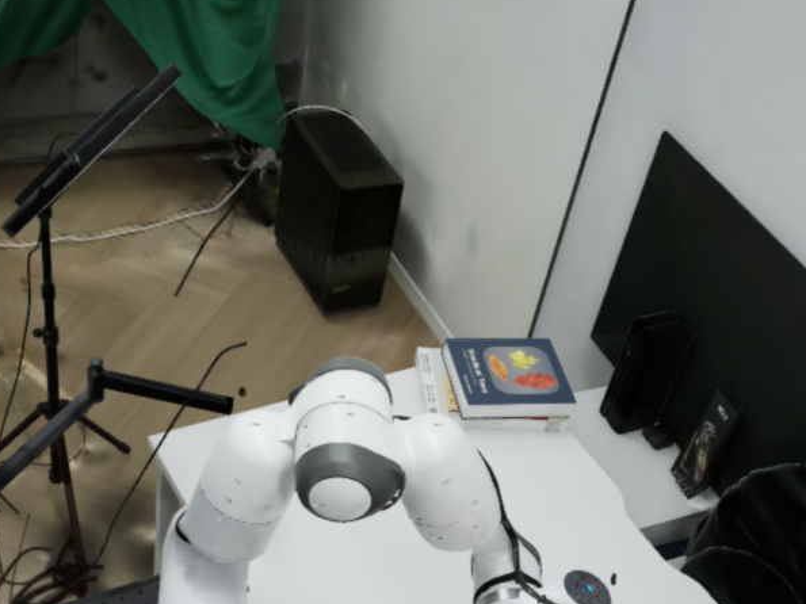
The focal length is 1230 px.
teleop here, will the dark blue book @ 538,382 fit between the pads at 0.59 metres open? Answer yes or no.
Yes

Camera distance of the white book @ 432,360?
2.59 metres

